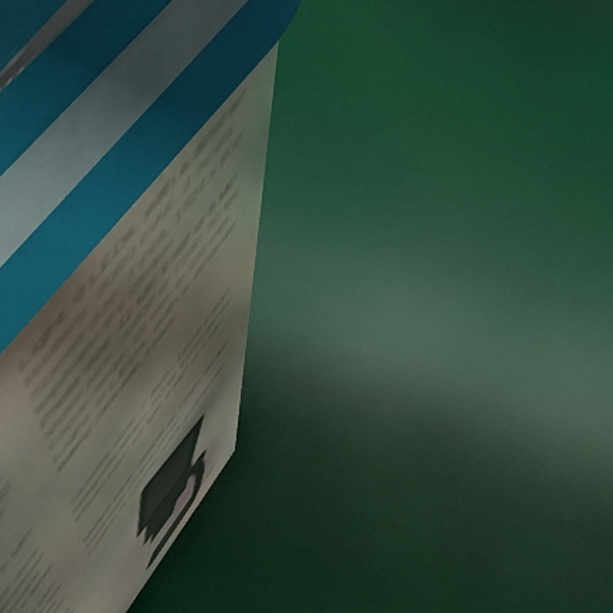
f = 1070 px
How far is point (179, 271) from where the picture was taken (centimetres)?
Roughly 19.6 centimetres from the viewpoint.

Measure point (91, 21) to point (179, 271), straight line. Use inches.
They're about 3.2 inches apart.

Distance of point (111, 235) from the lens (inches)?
That's 6.1 inches.

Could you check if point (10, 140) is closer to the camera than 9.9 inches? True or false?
True.

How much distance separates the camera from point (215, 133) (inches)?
Point (215, 133) sits about 6.8 inches away.

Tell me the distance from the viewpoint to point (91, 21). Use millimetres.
Around 119 millimetres.

